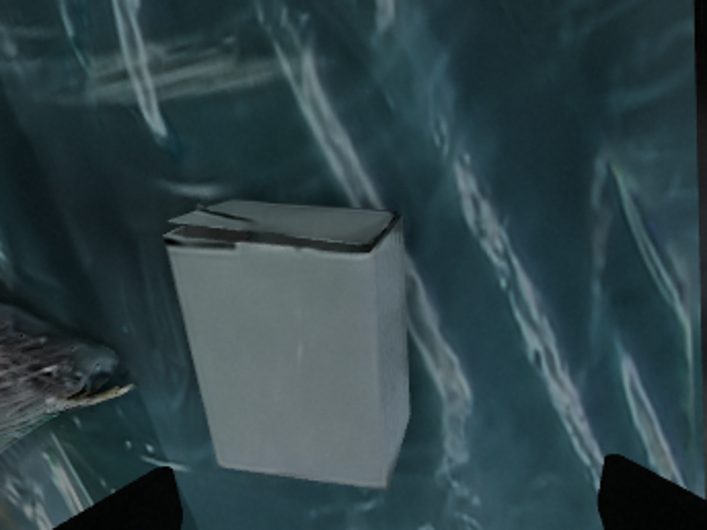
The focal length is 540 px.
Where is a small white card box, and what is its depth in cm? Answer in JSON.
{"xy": [331, 313], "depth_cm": 20.7}
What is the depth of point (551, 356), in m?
0.260
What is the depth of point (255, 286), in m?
0.209
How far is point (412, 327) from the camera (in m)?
0.269
